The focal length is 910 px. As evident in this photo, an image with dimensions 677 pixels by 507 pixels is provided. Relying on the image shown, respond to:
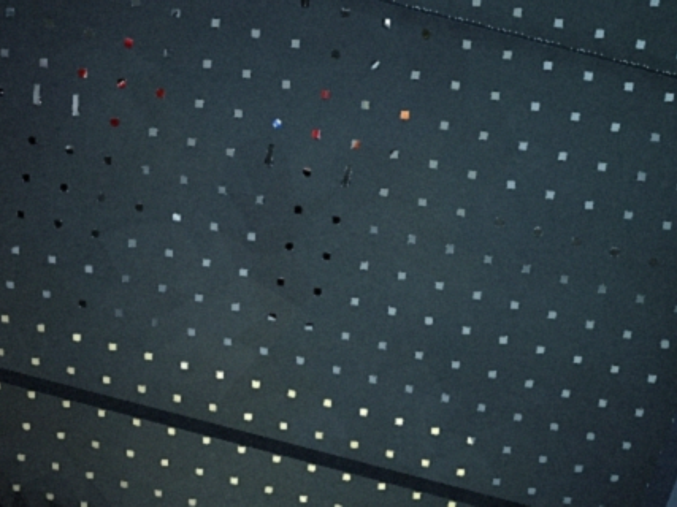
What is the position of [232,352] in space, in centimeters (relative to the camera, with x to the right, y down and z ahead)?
(-7.1, 6.6, 60.8)

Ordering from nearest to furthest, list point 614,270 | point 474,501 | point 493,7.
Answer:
1. point 493,7
2. point 614,270
3. point 474,501

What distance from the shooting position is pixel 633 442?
1.977 feet

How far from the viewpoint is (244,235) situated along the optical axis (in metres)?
0.585

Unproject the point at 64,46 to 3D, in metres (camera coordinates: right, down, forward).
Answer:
(-0.169, -0.128, 0.562)

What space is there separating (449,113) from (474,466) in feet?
0.790

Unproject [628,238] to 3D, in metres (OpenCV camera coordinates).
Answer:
(0.182, -0.009, 0.566)

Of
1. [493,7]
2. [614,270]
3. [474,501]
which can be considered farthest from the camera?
[474,501]

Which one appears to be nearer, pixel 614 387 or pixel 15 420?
pixel 614 387

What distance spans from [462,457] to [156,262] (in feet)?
0.800

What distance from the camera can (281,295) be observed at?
595mm

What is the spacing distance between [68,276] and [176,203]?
0.298 ft

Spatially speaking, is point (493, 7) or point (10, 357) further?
point (10, 357)

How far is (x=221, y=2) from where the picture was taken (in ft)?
1.794

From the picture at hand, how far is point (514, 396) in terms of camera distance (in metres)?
0.601

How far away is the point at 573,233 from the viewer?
0.568 meters

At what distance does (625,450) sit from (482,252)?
0.553 ft

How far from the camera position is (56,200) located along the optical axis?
1.934 ft

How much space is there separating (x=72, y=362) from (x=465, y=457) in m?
0.275

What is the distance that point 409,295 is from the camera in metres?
0.587

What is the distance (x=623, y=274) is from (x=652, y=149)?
8.1 centimetres

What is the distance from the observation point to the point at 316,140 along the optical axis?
1.853 ft
